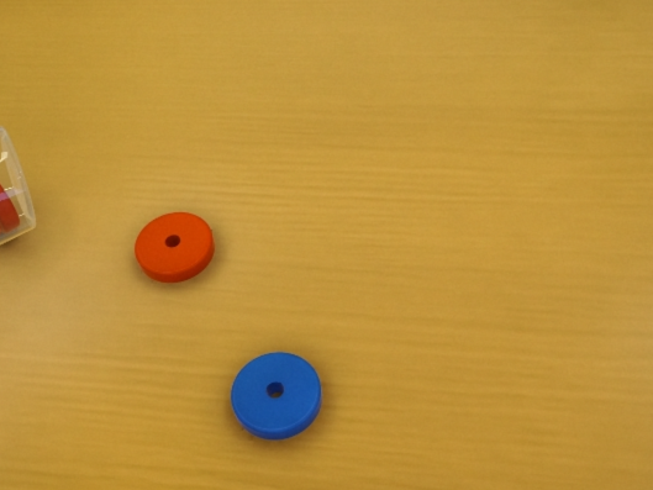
Does the gap between the lens and pixel (247, 407) exceed 20 centimetres?
A) No
B) Yes
Answer: B
how much further is pixel (472, 0) than the blue disc @ (245, 399) from the cam
A) 15.8 centimetres
B) 27.1 centimetres
C) 9.2 centimetres
Answer: A
How far is pixel (340, 162) from me, looking through this camera?
A) 26.7 centimetres
B) 46.0 centimetres
Answer: B
what depth is the red-orange disc @ (170, 246) at
A) 9.4 centimetres
B) 43.4 centimetres
C) 20.2 centimetres
Answer: B
Pixel (182, 375) or pixel (51, 146): which one is nearer the camera?
A) pixel (51, 146)
B) pixel (182, 375)
Answer: B
What's the range from the camera to pixel (70, 67)?
A) 30.1 centimetres
B) 17.1 centimetres
C) 9.7 centimetres
D) 52.9 centimetres
Answer: D
What's the as-the-crow-flies distance from pixel (70, 67) to pixel (340, 162)?
A) 18.3 centimetres
B) 6.1 centimetres
C) 3.5 centimetres
D) 10.6 centimetres
Answer: A
the camera and pixel (140, 186) more than 30 centimetres apart?
A) No
B) Yes
Answer: B
